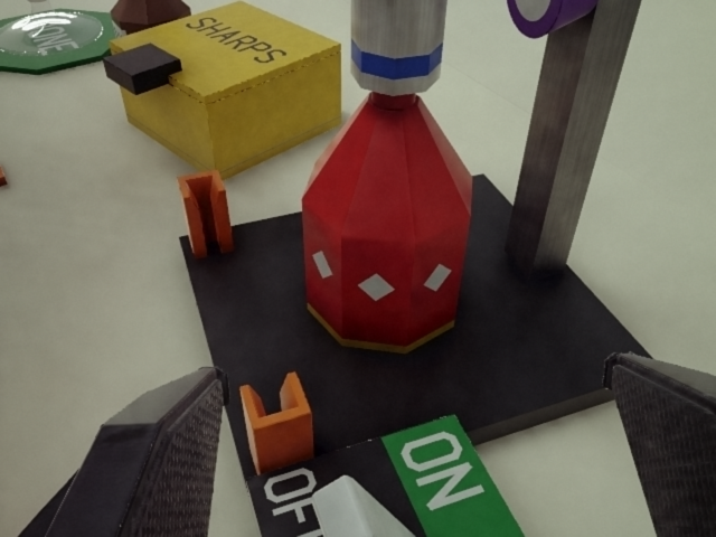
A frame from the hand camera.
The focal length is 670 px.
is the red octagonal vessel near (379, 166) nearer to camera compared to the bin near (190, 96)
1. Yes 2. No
1
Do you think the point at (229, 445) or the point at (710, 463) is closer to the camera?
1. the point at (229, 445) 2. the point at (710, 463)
2
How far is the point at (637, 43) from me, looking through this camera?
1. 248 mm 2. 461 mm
2
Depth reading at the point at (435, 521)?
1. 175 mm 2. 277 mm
1
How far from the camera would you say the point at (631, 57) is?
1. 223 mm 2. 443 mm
2
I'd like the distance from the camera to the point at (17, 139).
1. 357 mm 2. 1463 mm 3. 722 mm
1
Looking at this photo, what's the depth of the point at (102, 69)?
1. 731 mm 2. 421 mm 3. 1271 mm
2
